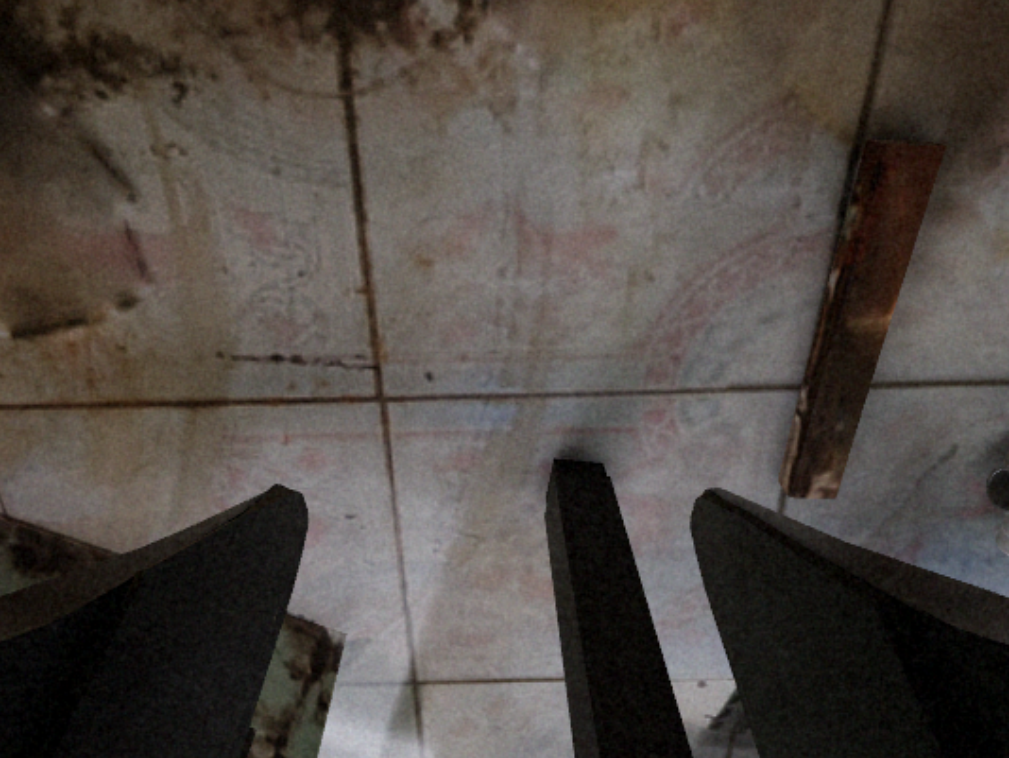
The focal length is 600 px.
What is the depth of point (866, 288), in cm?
37.5
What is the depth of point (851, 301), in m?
0.38
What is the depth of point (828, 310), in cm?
39.3
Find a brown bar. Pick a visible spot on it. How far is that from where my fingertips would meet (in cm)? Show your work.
Where the fingertips would meet: at (494, 488), depth ≈ 12.1 cm
Brown bar: at (820, 401), depth ≈ 40.7 cm
Forward = object depth - fingertip depth = 40.7 - 12.1 = 28.6 cm
Right of the fingertips ≈ 22.1 cm
Down from the fingertips ≈ 2.4 cm
Straight-line distance = sqrt(forward^2 + right^2 + down^2) = sqrt(28.6^2 + 22.1^2 + 2.4^2) = 36.2 cm
